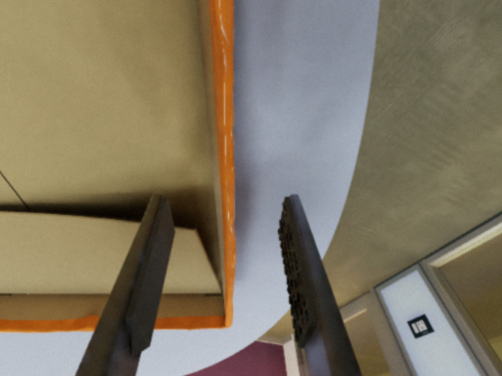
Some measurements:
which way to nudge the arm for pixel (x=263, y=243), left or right Right.
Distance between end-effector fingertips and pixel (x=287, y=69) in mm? Roughly 72 mm.
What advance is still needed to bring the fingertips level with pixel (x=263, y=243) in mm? Roughly 42 mm.
